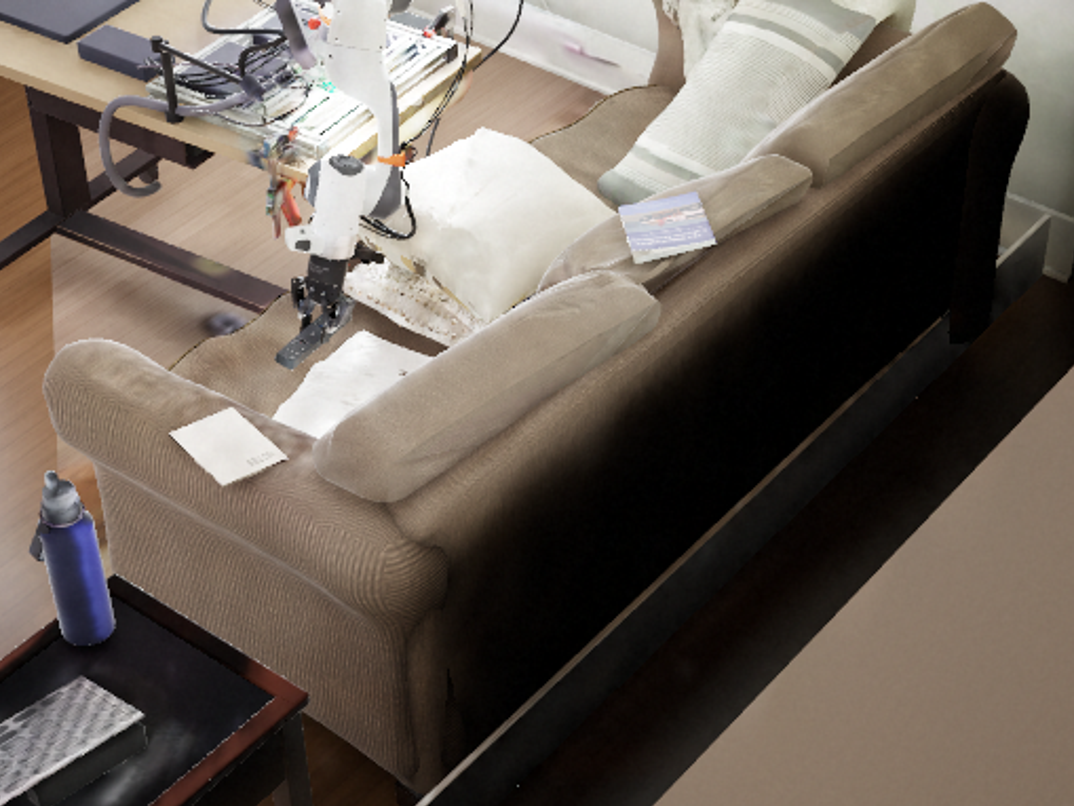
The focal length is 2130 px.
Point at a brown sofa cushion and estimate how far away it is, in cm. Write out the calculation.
Position in the image: (925, 72)
Opposite edges: (859, 70), (902, 132)
Span in the image = √((902 − 859)² + (132 − 70)²) = 75 px
Physical span ≈ 16.0 cm
Distance from the camera = focal length × physical span / span in the image = 2130 × 16.0 / 75 = 454.4 cm
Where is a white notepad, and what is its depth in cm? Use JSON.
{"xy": [237, 461], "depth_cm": 363.4}
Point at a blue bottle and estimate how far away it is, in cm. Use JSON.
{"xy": [68, 522], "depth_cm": 324.9}
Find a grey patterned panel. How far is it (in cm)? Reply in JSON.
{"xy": [41, 747], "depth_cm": 318.3}
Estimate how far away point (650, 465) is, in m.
4.030
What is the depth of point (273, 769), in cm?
334.5
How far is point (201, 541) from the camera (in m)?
3.931
